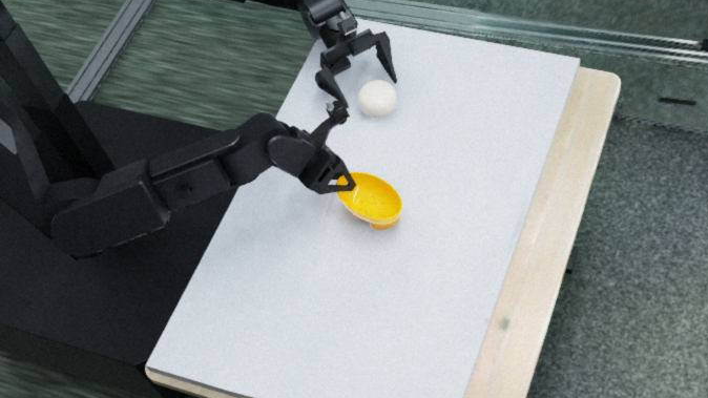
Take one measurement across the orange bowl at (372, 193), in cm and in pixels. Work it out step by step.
Actual size ≈ 8.0 cm
Opposite edges: (360, 219), (384, 180)
Size in pixels = √((384 − 360)² + (219 − 180)²) = 46 px
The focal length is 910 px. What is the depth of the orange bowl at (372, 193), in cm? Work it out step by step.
Depth = focal length × actual size ÷ size in pixels = 910 × 8.0 ÷ 46 = 158.3 cm
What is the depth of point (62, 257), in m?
2.001
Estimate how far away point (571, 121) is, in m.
1.623
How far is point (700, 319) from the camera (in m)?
2.007
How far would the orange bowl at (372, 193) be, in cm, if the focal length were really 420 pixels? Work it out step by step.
Depth = focal length × actual size ÷ size in pixels = 420 × 8.0 ÷ 46 = 73.0 cm
